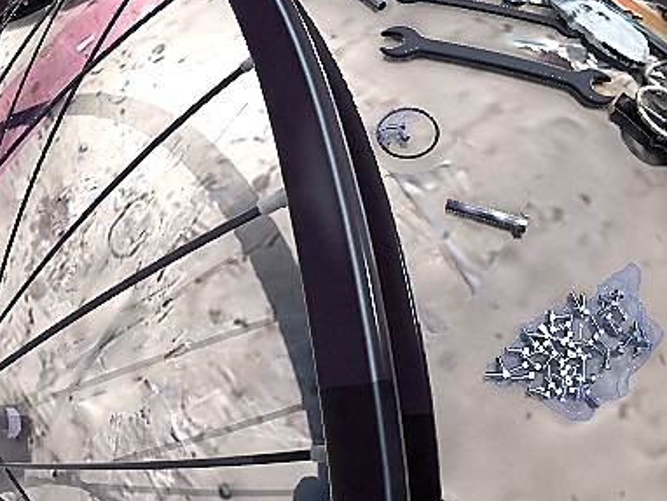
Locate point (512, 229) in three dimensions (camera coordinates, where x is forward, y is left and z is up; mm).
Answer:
(251, -99, 13)

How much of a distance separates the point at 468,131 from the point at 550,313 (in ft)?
0.396

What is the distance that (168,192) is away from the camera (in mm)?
296

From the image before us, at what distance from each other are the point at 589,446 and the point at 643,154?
186mm

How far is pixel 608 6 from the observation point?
11.24 inches

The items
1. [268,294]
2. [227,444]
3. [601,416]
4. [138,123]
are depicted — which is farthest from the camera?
[138,123]

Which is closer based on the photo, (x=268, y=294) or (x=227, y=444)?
(x=227, y=444)

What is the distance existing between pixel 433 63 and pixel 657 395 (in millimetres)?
249

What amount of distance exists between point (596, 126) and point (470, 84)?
0.282 ft

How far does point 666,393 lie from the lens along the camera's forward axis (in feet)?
0.671

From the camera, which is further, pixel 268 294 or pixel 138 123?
pixel 138 123

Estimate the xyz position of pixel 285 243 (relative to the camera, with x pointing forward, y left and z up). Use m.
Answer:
(0.270, 0.027, 0.004)

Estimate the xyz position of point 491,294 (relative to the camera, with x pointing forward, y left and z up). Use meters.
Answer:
(0.241, -0.083, -0.022)

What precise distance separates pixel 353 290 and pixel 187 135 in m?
0.273

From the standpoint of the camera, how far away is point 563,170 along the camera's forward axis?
258 mm

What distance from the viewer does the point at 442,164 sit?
0.889 feet

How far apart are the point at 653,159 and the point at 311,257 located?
0.909 ft

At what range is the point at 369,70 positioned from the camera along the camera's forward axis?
30.4 centimetres

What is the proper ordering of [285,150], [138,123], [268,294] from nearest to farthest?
[285,150]
[268,294]
[138,123]

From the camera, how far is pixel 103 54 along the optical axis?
0.135m

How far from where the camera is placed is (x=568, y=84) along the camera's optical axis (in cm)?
27.2

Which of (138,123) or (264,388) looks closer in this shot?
(264,388)

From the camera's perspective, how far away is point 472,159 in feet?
0.883
